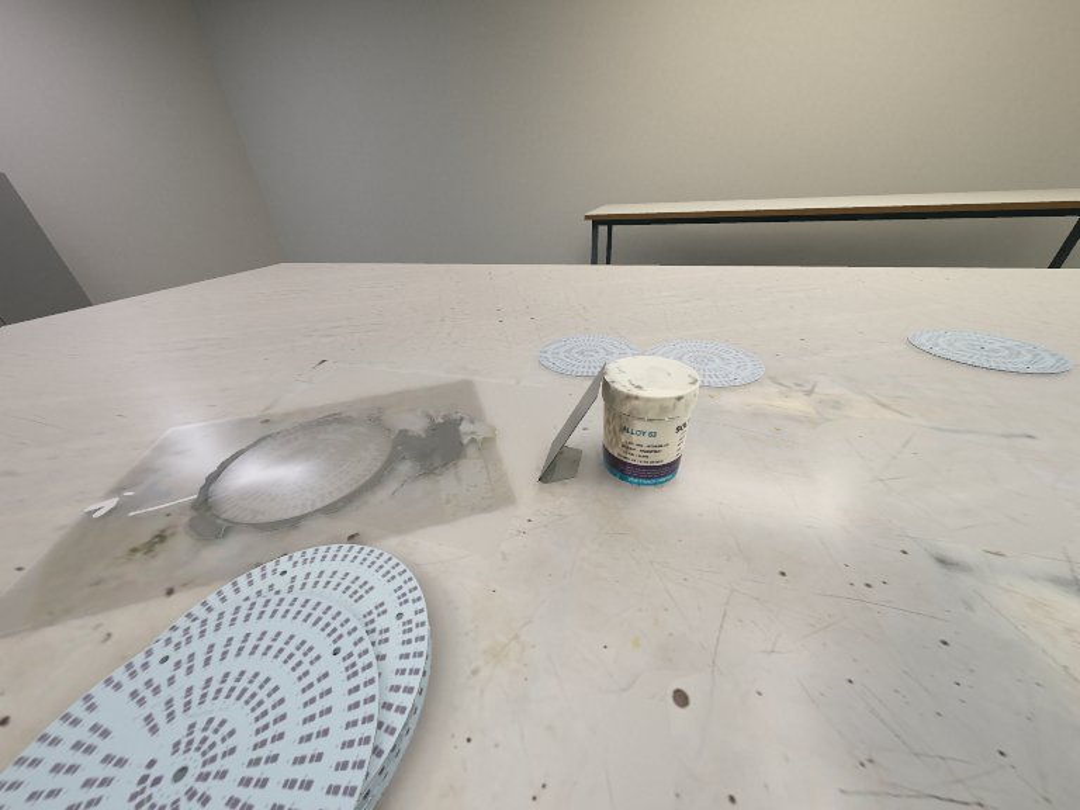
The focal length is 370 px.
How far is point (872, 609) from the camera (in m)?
0.182
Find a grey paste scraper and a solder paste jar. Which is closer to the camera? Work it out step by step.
Grey paste scraper: at (553, 470), depth ≈ 27.6 cm
Solder paste jar: at (629, 447), depth ≈ 24.5 cm
Comparison: 24.5 < 27.6
Closer to the camera: solder paste jar
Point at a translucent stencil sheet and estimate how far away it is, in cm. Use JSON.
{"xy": [200, 487], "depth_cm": 27.8}
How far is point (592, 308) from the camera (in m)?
0.628
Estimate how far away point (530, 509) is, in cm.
24.7
